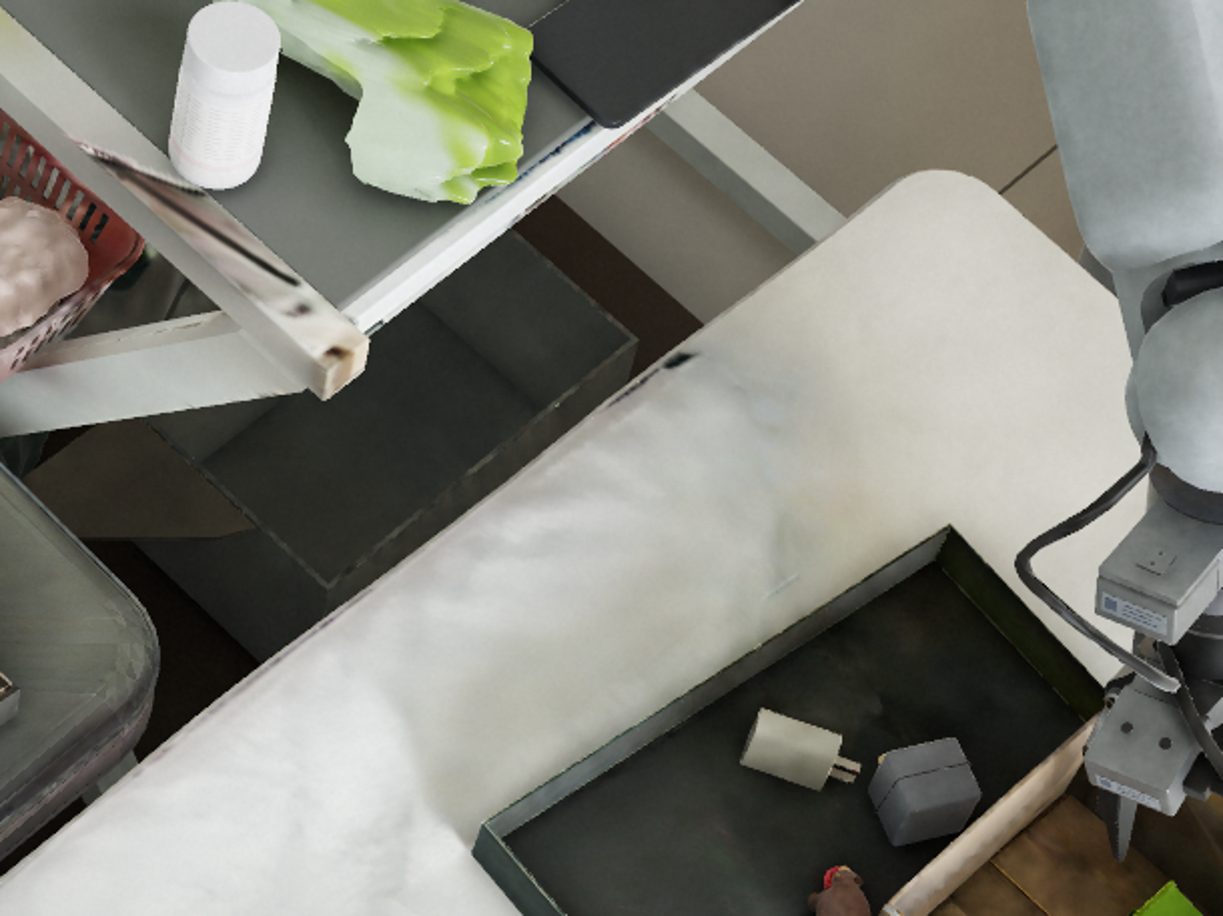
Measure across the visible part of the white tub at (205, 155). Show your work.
True span ≈ 4.6 cm
Opposite edges: (172, 117), (266, 132)
Span in the image = sqrt((266 - 172)^2 + (132 - 117)^2) = 95 px
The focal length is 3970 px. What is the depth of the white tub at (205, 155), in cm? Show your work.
Depth = focal length * true span / span in the image = 3970 * 4.6 / 95 = 192.2 cm
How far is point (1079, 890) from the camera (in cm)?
206.9
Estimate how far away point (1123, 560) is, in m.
1.808
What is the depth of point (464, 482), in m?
2.444
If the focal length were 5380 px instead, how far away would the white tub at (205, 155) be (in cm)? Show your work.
Depth = focal length * true span / span in the image = 5380 * 4.6 / 95 = 260.5 cm
